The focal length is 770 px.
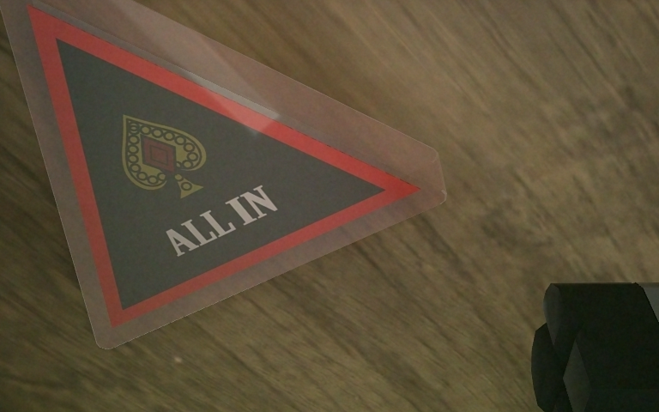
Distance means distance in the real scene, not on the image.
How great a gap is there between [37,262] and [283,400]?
58mm

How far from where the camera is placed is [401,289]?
0.466 ft

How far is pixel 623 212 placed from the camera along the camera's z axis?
13.1cm

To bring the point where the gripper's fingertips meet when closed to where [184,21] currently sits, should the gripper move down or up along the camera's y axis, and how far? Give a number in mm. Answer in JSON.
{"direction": "up", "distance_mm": 39}

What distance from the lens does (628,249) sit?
136 mm

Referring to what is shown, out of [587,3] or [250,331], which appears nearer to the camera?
[587,3]

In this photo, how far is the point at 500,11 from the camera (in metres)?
0.11

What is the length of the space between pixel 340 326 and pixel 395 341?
1.2 cm

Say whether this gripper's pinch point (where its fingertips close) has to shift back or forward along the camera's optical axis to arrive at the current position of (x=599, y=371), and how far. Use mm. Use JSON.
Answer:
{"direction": "back", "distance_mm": 18}

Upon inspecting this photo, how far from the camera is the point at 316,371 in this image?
0.16m

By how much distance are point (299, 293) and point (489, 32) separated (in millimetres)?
60

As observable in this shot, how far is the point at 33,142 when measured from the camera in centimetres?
12.1

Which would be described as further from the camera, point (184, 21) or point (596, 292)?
point (184, 21)

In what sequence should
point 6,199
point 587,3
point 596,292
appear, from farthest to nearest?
1. point 6,199
2. point 587,3
3. point 596,292

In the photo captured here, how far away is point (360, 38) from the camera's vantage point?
110 millimetres

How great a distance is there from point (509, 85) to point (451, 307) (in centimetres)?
4.8

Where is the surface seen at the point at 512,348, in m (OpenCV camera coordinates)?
(0.036, 0.028, 0.153)

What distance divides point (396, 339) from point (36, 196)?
7.2 centimetres

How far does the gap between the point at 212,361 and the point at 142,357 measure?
1.4 cm

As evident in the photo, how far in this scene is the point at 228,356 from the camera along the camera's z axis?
0.15 m

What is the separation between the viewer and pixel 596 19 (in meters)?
0.11

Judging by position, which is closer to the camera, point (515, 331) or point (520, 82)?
point (520, 82)

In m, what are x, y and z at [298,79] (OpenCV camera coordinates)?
(-0.005, -0.019, 0.114)

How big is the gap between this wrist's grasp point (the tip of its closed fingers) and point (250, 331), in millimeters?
54

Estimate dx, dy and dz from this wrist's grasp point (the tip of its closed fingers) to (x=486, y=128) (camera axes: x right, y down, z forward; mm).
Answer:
(35, -25, 24)

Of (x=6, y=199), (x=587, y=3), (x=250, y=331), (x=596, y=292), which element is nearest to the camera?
(x=596, y=292)

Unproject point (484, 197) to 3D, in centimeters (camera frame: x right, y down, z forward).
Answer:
(2.6, -0.1, 12.9)
